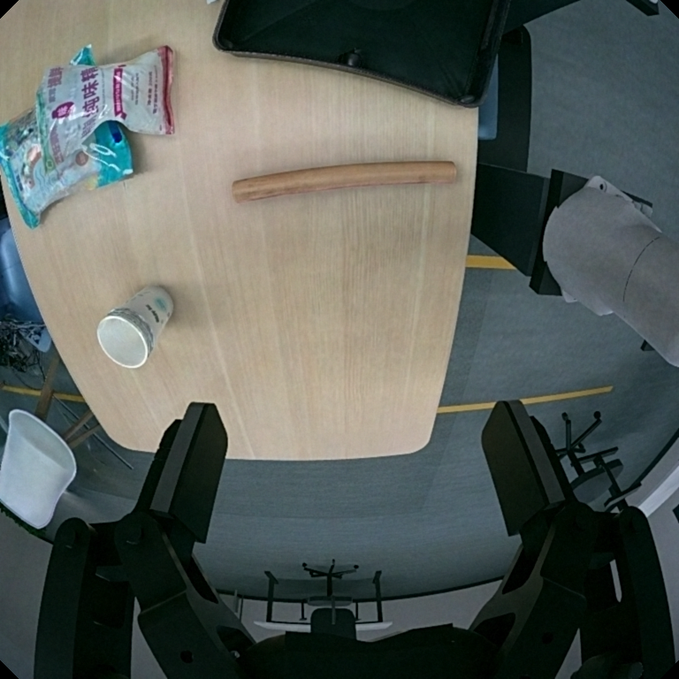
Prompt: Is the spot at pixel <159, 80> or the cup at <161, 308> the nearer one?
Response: The spot at pixel <159, 80>

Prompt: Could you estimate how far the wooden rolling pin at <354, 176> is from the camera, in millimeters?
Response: 300 mm

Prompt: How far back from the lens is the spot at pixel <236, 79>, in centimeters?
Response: 25.3 cm

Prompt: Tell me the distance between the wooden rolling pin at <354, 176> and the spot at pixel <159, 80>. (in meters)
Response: 0.249 m

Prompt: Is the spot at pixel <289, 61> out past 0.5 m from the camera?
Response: No

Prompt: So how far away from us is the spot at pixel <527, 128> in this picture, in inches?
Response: 30.8 in

